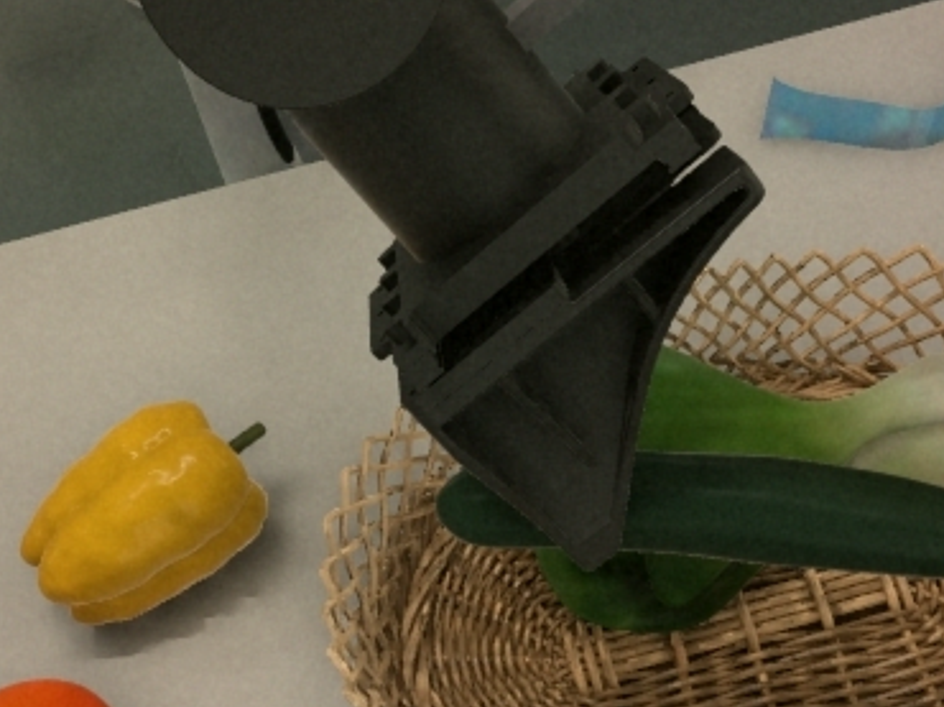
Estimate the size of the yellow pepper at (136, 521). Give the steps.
Physical size: about 11.2 cm
Opposite edges: (45, 598), (258, 421)
Apparent size = sqrt((258 - 45)^2 + (598 - 421)^2) = 277 px
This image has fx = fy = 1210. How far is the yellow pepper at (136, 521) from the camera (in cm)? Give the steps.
Distance = focal length * physical size / apparent size = 1210 * 11.2 / 277 = 48.9 cm
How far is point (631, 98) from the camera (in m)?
0.300
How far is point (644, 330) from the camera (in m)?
0.311
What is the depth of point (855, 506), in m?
0.340
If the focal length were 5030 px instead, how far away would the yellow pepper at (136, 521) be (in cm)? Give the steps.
Distance = focal length * physical size / apparent size = 5030 * 11.2 / 277 = 203.4 cm
